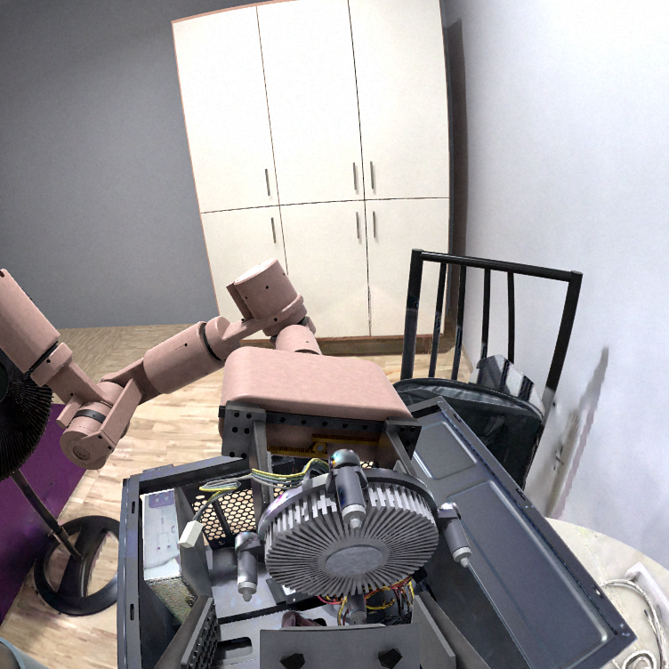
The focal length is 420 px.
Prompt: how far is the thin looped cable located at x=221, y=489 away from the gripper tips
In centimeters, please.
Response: 7.1

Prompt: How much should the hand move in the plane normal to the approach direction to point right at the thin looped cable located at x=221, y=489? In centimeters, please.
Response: left: 3.9 / up: 5.7

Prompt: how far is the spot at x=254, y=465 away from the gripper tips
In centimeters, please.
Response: 10.6

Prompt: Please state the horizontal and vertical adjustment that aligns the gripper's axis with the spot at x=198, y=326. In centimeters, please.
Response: left: 13.0 / up: 17.7

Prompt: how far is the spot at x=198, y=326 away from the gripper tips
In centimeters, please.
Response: 41.5

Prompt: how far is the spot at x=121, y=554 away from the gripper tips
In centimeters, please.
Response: 31.6

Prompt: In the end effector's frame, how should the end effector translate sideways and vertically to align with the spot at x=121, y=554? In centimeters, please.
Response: left: 19.1 / down: 8.0

